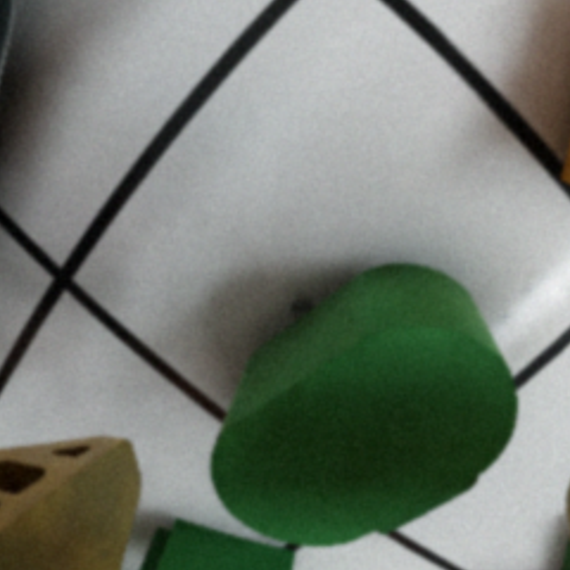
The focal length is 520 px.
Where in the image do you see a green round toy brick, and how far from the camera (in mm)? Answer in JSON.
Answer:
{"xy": [328, 454], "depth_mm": 92}

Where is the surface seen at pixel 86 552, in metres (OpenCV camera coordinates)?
(-0.034, 0.044, 0.074)

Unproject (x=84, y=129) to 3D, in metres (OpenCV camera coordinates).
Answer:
(-0.047, -0.035, 0.109)

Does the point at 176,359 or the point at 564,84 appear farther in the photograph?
the point at 176,359

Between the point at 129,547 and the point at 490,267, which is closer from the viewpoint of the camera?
the point at 490,267

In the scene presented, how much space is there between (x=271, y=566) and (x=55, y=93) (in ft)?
0.461

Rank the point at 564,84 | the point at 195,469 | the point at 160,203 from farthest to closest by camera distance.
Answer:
the point at 195,469 → the point at 160,203 → the point at 564,84

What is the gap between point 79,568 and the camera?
0.071 m

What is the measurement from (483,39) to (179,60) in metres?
0.063

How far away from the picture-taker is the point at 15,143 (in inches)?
4.42

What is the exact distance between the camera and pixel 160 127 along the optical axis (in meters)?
0.106

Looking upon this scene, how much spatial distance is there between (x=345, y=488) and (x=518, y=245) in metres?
0.063

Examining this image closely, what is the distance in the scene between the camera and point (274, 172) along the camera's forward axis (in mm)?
107

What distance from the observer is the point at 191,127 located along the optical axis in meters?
0.105

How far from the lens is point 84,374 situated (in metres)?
0.133

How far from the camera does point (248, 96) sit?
0.101m

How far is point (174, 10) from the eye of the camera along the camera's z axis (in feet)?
0.317

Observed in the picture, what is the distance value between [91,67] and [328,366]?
0.082 m
